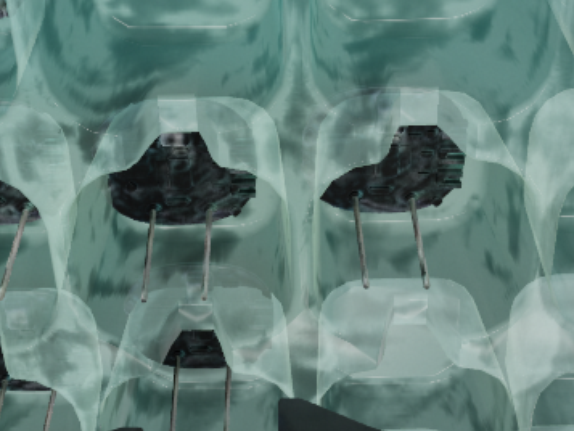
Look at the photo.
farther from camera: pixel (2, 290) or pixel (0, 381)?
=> pixel (0, 381)
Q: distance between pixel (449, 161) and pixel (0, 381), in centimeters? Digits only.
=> 8.3
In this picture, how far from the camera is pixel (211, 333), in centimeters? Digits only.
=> 16.5
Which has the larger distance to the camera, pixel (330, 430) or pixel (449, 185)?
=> pixel (449, 185)
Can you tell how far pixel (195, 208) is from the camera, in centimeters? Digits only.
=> 15.4
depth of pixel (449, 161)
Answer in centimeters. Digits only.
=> 14.9
